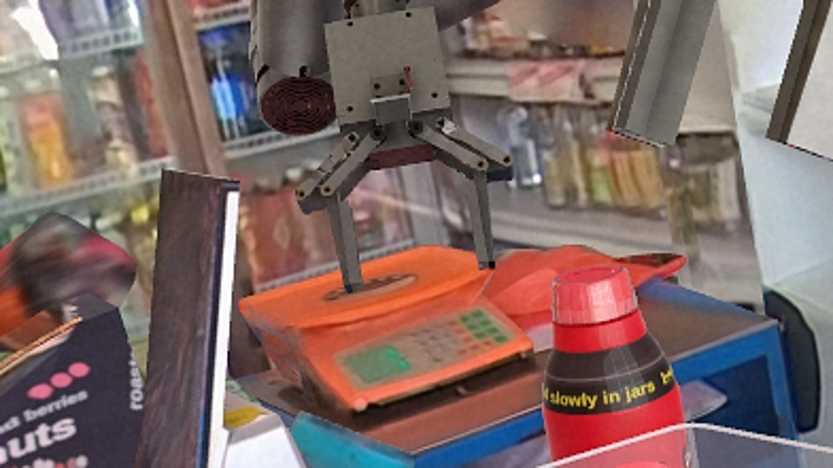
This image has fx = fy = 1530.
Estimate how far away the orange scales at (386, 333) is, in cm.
195.5
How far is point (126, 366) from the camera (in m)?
1.44
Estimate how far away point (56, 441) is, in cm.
138.1
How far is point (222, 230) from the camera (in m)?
1.16
